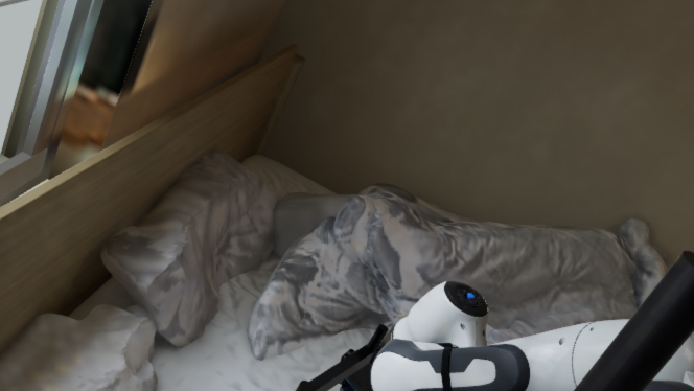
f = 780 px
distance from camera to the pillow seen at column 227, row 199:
1.72 m
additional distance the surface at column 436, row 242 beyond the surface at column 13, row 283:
0.63 m
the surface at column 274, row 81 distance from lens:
2.16 m
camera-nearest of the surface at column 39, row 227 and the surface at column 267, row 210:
The surface at column 39, row 227
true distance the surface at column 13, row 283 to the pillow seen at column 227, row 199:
0.63 m
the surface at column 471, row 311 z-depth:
1.08 m
